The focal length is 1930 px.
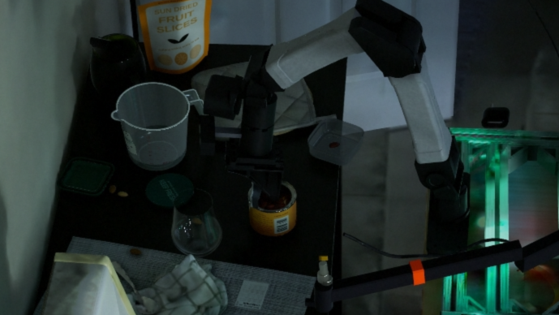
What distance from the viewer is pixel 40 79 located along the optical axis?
132.46 inches

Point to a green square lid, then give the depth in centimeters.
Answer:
[83,179], 353.4 centimeters

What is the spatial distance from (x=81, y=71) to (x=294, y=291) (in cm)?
73.0

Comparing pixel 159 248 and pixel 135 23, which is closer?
pixel 159 248

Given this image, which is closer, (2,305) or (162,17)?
(2,305)

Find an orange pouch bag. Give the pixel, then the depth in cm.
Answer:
(164,23), 367.2 cm

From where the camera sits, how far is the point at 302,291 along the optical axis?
3.31 meters

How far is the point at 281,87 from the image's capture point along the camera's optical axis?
3.23 m

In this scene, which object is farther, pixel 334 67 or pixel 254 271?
pixel 334 67

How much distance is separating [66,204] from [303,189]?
1.401 feet

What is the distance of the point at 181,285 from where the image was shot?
3268 mm

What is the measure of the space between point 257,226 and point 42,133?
1.347ft

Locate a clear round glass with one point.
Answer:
(187,234)

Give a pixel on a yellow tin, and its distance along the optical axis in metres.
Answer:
(257, 220), 3.402 metres

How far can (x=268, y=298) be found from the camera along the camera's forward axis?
3.31 m

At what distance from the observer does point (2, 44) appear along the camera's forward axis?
3.04 m

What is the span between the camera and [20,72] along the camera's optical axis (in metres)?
3.19

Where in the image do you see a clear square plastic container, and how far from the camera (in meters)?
(340, 154), 3.568 meters

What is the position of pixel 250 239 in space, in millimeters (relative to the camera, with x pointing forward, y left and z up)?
(3414, 52, -145)

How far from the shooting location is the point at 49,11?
11.221ft

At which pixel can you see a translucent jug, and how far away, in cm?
(143,111), 358.1 cm

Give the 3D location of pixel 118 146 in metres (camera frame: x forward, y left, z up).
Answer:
(3.605, 0.301, 0.020)

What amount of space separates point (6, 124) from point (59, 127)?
0.46 m
